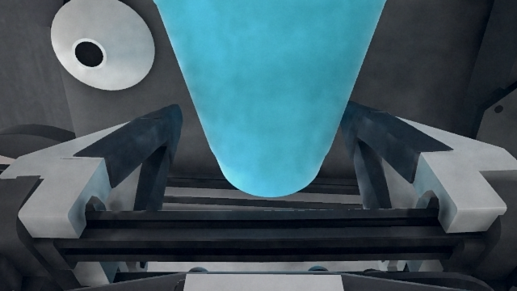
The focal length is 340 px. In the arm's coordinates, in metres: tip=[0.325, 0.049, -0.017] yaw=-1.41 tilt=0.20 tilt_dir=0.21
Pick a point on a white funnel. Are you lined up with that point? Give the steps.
White funnel: pixel (112, 19)
Going straight down, the gripper lands at: (261, 86)
Error right in the image: about -0.077 m
Error up in the image: about 0.038 m
Image right, in the arm's axes = (cos(yaw), sin(yaw)) = (cos(-1.41), sin(-1.41)) = (0.160, -0.987)
Image up, in the arm's axes = (-sin(yaw), cos(yaw)) = (0.987, 0.160)
Move = error right * image right + error up * image up = -0.077 * (0.160, -0.987) + 0.038 * (0.987, 0.160) = (0.025, 0.082) m
Goal = tip + move = (0.325, 0.049) + (0.025, 0.082) = (0.350, 0.131) m
Length of the move = sqrt(0.025^2 + 0.082^2) = 0.086 m
Lined up (within 0.02 m)? 0.086 >= 0.02, so no
